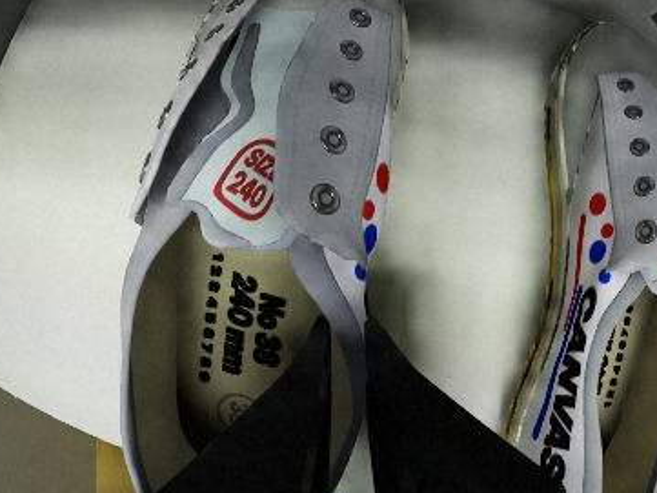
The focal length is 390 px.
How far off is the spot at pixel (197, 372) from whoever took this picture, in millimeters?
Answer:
The camera is 144 mm from the spot at pixel (197, 372).
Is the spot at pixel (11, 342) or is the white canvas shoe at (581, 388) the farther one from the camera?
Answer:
My answer is the spot at pixel (11, 342).
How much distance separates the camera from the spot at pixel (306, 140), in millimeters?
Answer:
Roughly 99 mm.
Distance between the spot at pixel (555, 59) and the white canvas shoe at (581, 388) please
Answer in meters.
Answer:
Roughly 0.169 m.
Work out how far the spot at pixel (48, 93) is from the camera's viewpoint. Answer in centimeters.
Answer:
Its depth is about 18.2 cm.
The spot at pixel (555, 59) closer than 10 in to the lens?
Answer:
Yes.
